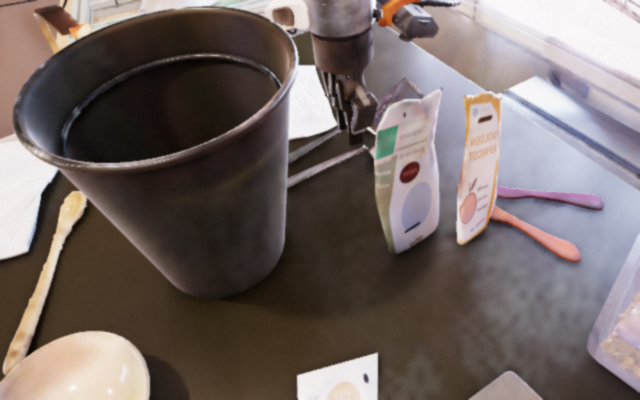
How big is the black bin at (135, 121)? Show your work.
Physical size ≈ 29.4 cm
Edges: (93, 32), (285, 209)
Size in the image = √((285 - 93)² + (209 - 32)²) = 261 px
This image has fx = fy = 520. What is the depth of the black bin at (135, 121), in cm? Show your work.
Distance from the camera = focal length · physical size / size in the image = 520 · 29.4 / 261 = 58.6 cm
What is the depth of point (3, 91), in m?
1.99
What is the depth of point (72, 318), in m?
0.64
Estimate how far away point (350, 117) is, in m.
0.69
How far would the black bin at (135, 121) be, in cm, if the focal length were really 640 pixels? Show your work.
Distance from the camera = focal length · physical size / size in the image = 640 · 29.4 / 261 = 72.1 cm
